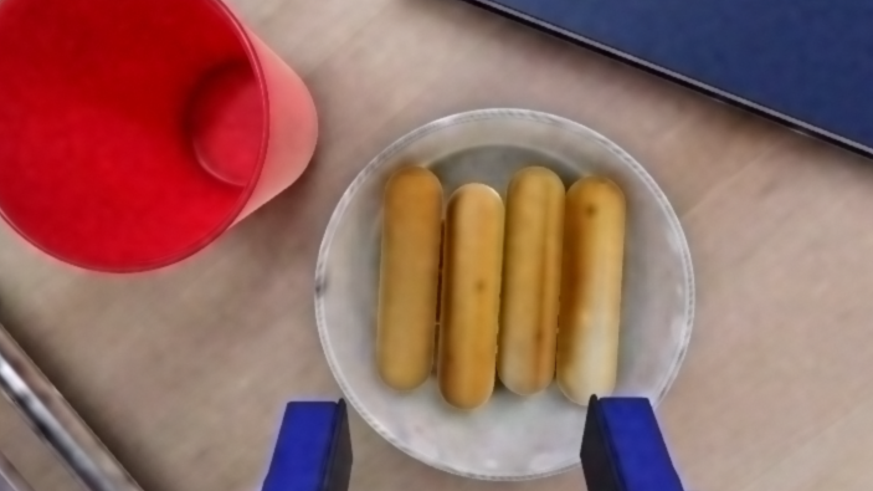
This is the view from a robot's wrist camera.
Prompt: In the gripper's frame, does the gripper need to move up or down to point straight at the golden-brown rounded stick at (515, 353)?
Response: down

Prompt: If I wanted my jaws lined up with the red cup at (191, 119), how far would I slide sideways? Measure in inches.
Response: left 4.0

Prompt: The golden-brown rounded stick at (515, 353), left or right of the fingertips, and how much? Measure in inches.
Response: right 0.7

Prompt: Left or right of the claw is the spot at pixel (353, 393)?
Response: left

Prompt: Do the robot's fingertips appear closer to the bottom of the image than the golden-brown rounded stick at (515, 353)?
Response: yes

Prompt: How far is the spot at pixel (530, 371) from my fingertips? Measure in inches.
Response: 2.3

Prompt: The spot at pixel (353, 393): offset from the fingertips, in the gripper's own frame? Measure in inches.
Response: left 1.3, down 1.4, forward 1.6

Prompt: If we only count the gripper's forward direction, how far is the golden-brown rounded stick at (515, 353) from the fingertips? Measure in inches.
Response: 1.9

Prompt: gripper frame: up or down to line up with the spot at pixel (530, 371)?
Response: down

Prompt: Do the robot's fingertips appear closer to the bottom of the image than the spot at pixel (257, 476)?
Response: no

